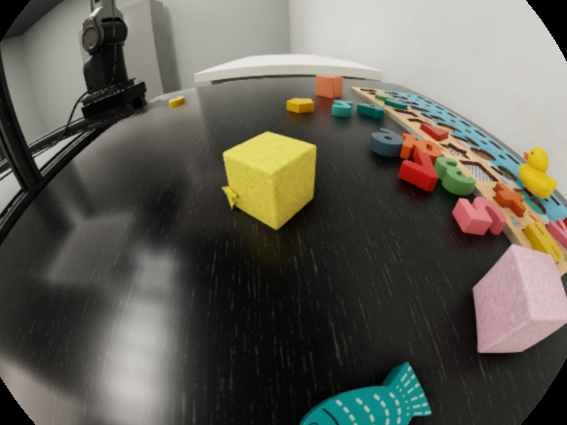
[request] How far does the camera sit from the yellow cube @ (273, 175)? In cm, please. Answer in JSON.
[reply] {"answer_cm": 9.0}
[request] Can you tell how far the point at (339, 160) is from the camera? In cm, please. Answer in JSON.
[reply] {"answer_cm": 16.6}
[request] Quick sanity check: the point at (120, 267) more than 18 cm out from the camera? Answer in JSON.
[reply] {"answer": false}
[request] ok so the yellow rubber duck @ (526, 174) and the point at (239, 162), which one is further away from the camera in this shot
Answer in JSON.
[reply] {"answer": "yellow rubber duck @ (526, 174)"}
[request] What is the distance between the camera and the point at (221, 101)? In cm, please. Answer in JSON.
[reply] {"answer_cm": 32.9}
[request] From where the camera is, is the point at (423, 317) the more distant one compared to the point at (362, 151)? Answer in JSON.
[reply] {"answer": false}
